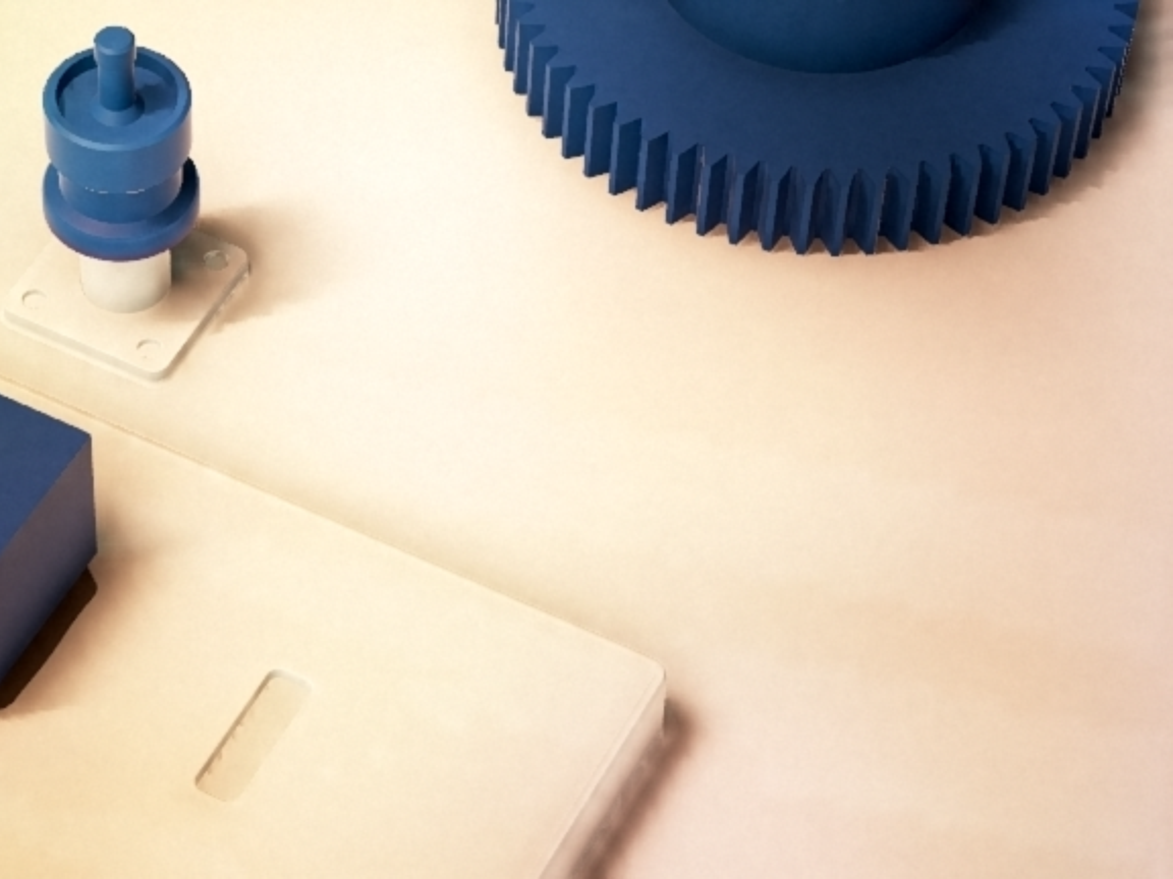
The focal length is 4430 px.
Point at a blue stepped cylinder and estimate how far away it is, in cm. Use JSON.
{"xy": [117, 200], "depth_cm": 39.7}
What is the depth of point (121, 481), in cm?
39.0
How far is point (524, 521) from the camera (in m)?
0.399
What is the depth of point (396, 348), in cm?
41.1
